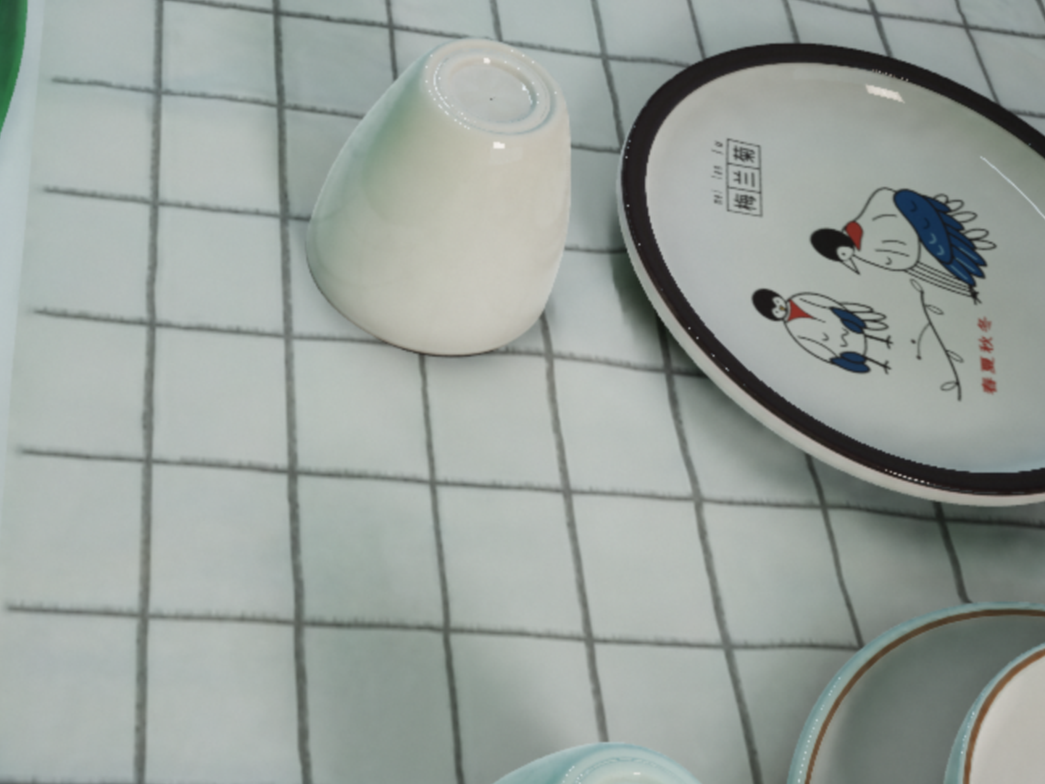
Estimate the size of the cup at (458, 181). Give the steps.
Actual size ≈ 9.3 cm
Edge pixels: (393, 346), (513, 47)
Size in the image = sqrt((513 - 393)^2 + (346 - 47)^2) = 322 px
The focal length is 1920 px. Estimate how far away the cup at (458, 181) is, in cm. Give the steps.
Distance = focal length * actual size / size in the image = 1920 * 9.3 / 322 = 55.5 cm
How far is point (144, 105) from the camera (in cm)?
60.1
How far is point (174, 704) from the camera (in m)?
0.46
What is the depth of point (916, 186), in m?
0.66
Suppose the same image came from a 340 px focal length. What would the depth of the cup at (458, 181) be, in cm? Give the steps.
Distance = focal length * actual size / size in the image = 340 * 9.3 / 322 = 9.8 cm
